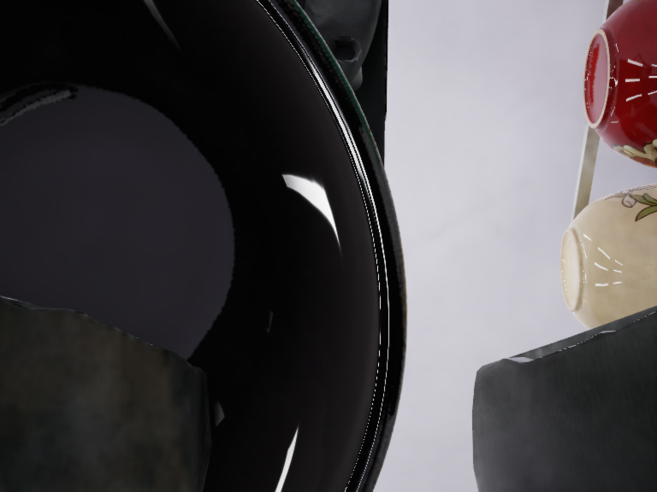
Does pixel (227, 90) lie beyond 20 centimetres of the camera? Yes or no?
No
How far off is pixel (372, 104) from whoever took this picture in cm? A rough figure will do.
22 centimetres
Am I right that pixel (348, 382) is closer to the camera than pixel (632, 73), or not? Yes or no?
Yes
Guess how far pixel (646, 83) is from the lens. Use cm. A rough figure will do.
42 centimetres
